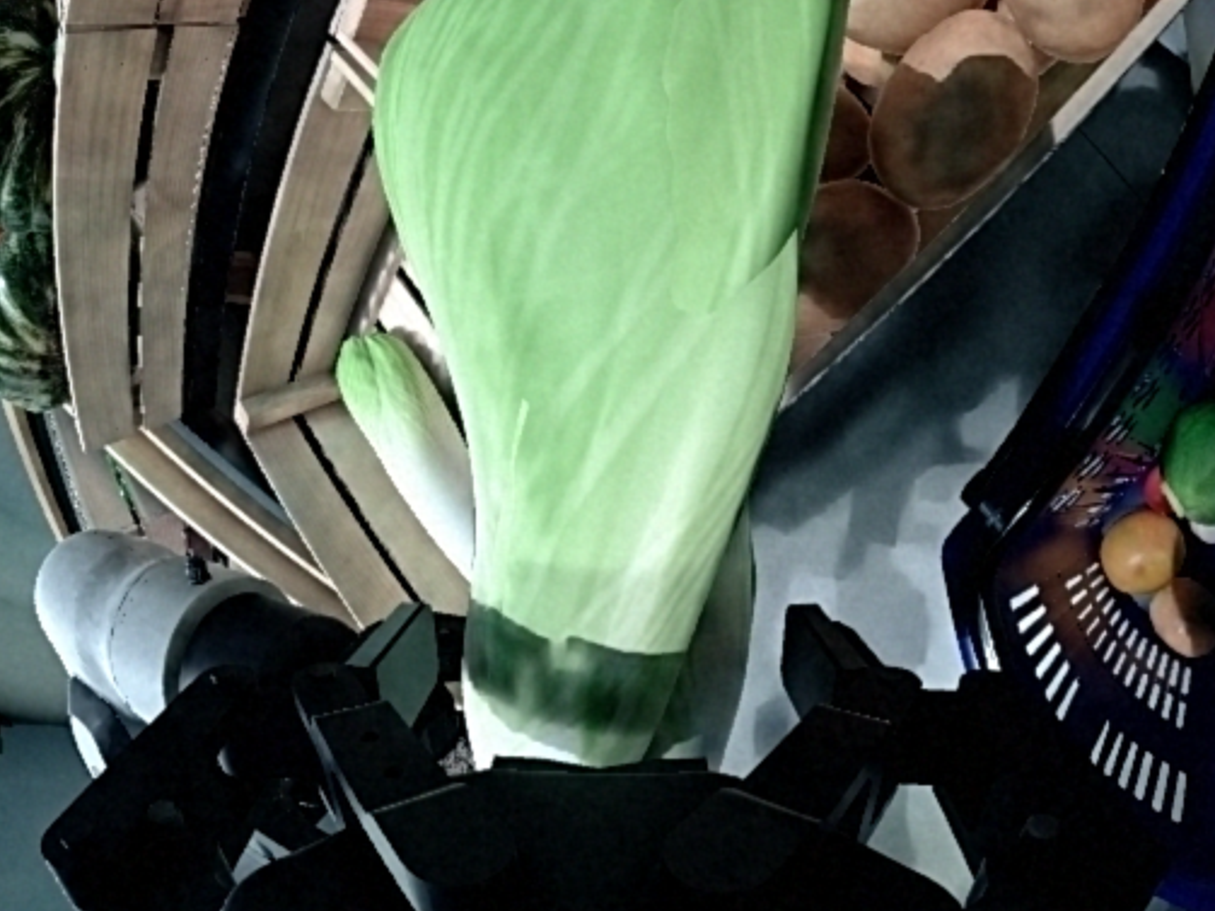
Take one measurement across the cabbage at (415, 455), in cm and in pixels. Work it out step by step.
Actual size ≈ 7.3 cm
Edge pixels: (389, 472), (456, 430)
Apparent size = √((456 - 389)² + (472 - 430)²) = 79 px
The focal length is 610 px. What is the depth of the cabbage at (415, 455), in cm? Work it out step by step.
Distance from the camera = focal length × actual size / apparent size = 610 × 7.3 / 79 = 56.4 cm
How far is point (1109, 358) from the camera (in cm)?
23.8
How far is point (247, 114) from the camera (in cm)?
35.6
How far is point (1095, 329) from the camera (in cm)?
23.2
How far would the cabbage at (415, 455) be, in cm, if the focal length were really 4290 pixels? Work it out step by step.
Distance from the camera = focal length × actual size / apparent size = 4290 × 7.3 / 79 = 396.4 cm
